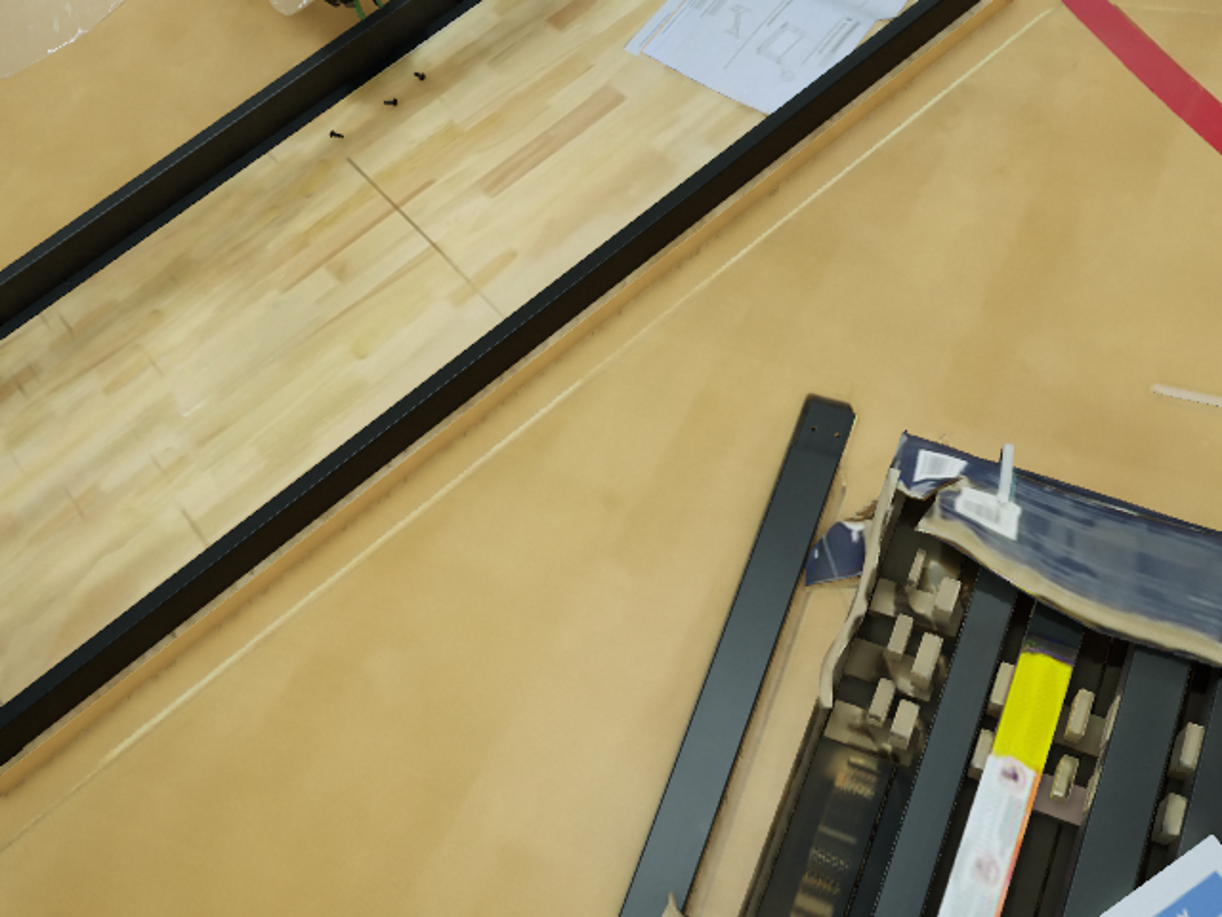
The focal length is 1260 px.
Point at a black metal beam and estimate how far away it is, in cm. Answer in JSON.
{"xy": [1106, 831], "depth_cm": 114.3}
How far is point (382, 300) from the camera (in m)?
1.626
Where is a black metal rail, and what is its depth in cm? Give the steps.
Location: (745, 625)
Endpoints: (714, 656), (767, 675)
Span in pixels = √((767 − 714)² + (675 − 656)²) = 56 px
Actual span ≈ 6.0 cm
Depth = focal length × actual span ÷ span in pixels = 1260 × 6.0 ÷ 56 = 135.0 cm
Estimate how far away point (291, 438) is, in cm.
155.2
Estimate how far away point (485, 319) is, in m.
1.588
